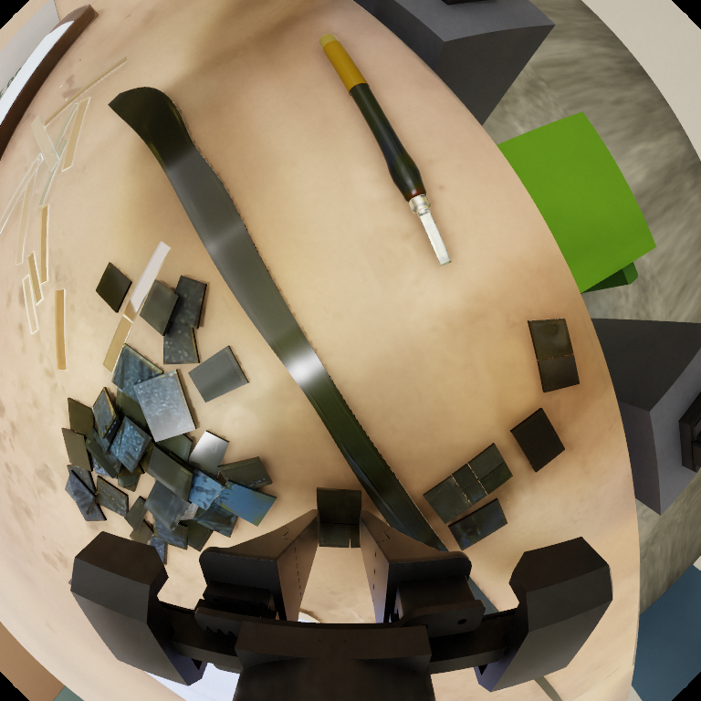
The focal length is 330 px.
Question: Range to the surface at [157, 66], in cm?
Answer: 15 centimeters

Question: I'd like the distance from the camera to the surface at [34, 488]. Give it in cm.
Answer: 19 centimeters

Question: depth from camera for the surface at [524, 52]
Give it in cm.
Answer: 19 centimeters

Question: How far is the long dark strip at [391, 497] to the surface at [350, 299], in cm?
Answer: 12 centimeters

